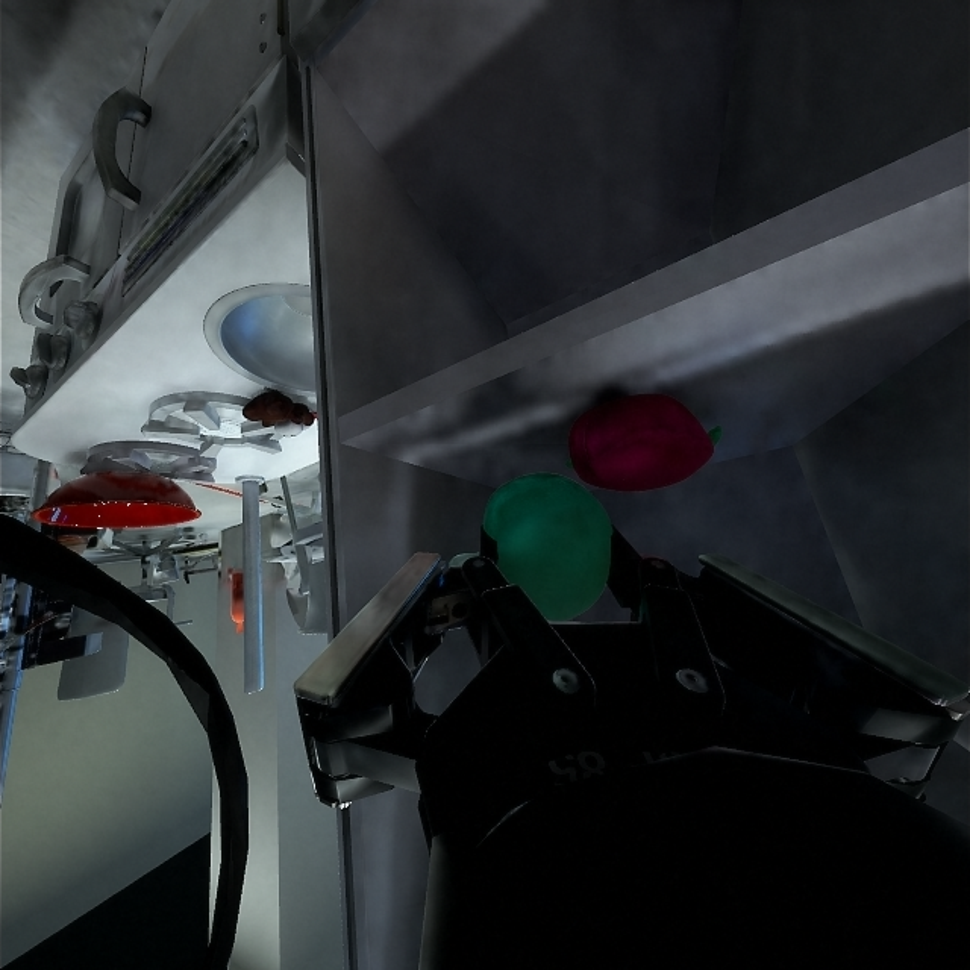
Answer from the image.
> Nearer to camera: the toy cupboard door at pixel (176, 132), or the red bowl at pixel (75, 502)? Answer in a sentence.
It's the toy cupboard door.
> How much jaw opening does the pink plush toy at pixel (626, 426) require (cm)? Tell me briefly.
Just about 4.1 cm.
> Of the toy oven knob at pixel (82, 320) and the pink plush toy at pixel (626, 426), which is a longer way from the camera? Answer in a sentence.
The toy oven knob is more distant.
